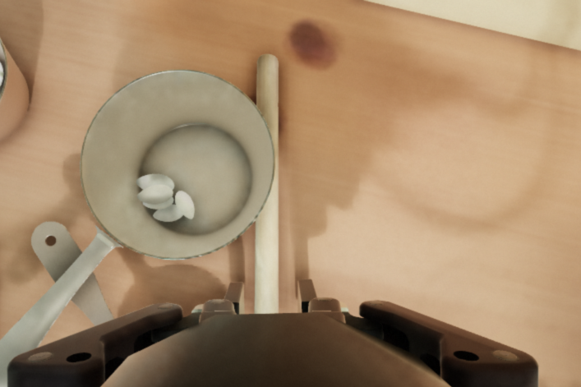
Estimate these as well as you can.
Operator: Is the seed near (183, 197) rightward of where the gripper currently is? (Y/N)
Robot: N
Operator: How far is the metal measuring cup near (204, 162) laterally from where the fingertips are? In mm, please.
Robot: 36 mm left
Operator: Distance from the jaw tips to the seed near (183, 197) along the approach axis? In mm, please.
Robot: 10 mm
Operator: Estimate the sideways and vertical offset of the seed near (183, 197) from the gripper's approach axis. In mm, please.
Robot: 46 mm left, 52 mm up
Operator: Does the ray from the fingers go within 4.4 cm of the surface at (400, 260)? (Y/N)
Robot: N
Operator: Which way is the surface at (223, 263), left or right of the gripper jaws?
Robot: left
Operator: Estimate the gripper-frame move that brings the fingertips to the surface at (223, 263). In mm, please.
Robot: 25 mm left, 18 mm up, 12 mm forward
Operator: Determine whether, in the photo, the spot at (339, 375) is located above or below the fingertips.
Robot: below
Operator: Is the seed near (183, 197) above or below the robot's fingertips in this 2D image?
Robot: above
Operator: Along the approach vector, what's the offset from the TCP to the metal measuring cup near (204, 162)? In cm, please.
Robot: 1.8 cm
